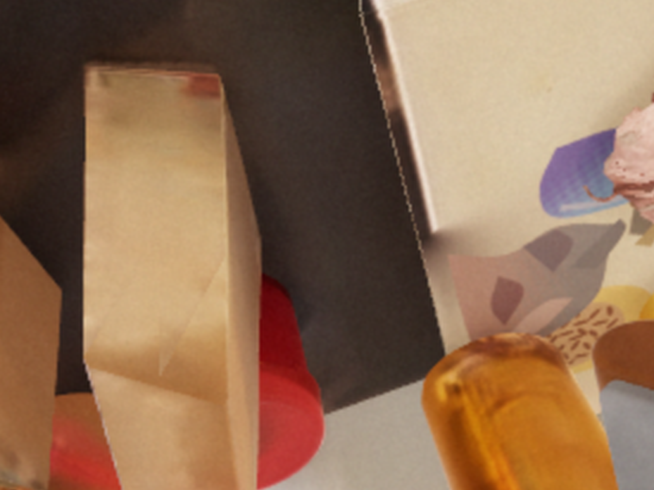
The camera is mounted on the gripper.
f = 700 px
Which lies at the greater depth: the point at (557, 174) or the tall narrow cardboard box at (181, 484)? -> the point at (557, 174)
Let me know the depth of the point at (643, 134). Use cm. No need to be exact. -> ~24 cm
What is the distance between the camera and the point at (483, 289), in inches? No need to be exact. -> ~12 in
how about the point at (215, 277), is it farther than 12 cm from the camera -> yes
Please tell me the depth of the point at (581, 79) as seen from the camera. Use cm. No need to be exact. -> ~24 cm
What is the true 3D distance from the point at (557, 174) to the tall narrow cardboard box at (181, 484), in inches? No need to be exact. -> ~7 in
